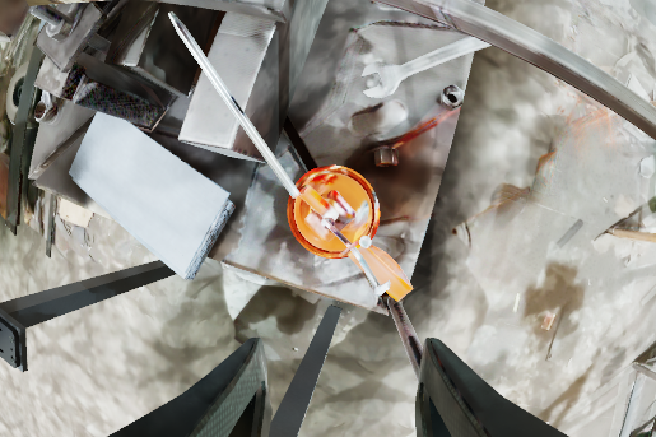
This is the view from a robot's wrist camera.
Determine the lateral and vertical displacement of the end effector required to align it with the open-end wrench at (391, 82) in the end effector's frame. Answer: 4.7cm right and 5.6cm up should do it.
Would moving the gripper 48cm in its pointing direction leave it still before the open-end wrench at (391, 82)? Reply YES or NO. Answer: NO
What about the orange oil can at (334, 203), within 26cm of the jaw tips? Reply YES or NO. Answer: YES
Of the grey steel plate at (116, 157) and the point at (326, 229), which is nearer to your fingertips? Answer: Go with the point at (326, 229).
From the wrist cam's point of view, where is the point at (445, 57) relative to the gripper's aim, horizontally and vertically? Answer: Move 10.2cm right and 8.4cm up to align with the point at (445, 57).
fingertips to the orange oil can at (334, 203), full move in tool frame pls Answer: The fingertips will meet the orange oil can at (334, 203) after a gripper-frame move of 0.6cm left, 2.0cm down and 16.6cm forward.
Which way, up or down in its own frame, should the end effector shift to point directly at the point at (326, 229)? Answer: To aim directly at the point at (326, 229), the end effector must shift, in its own frame, down.
